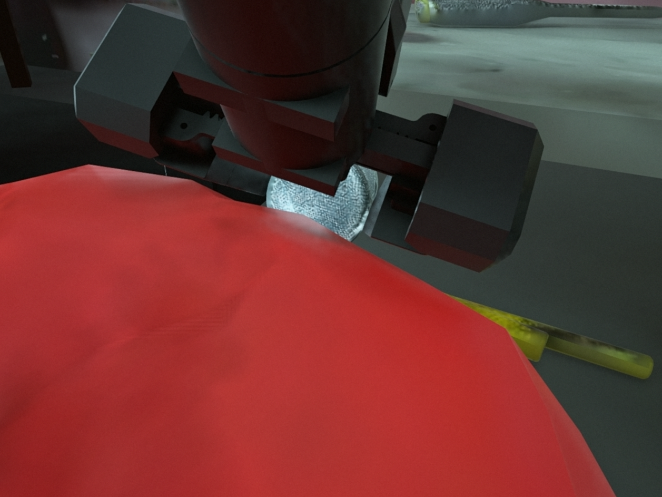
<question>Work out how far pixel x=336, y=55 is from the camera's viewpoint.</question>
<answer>The depth is 10.9 centimeters.</answer>
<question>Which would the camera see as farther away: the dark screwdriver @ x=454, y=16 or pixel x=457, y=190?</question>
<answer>The dark screwdriver @ x=454, y=16 is farther.</answer>
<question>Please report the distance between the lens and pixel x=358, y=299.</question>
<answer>I'd say 13.1 centimeters.</answer>
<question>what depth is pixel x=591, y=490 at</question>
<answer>Somewhere near 12.3 centimeters.</answer>
